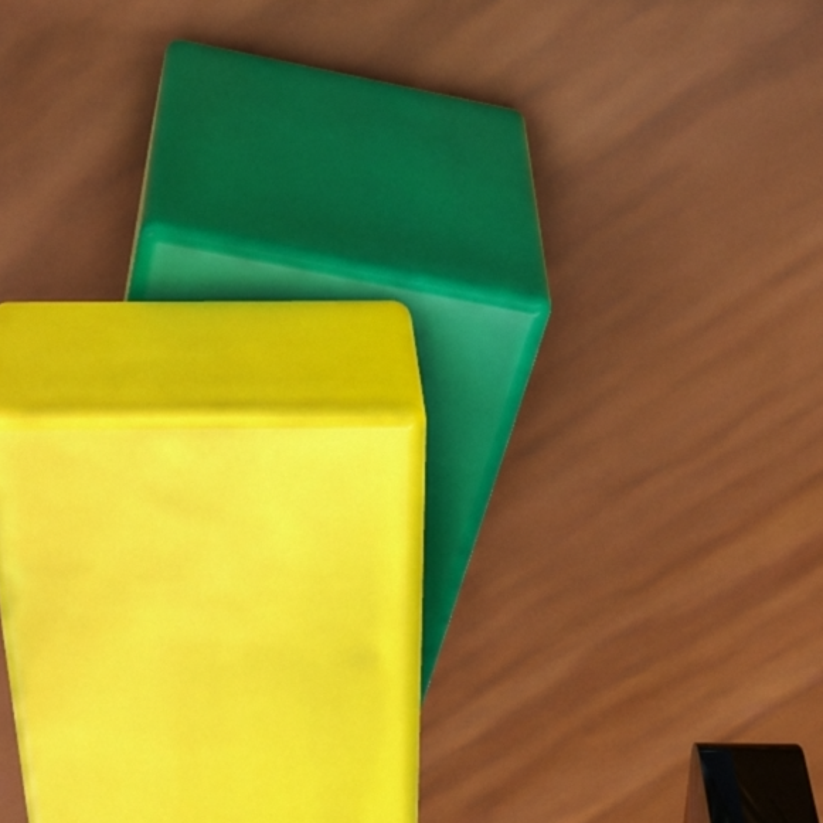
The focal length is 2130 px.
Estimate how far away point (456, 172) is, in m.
0.16
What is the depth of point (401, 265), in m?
0.15
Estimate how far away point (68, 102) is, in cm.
17.0
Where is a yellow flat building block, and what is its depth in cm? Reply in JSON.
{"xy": [207, 461], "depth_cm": 13.6}
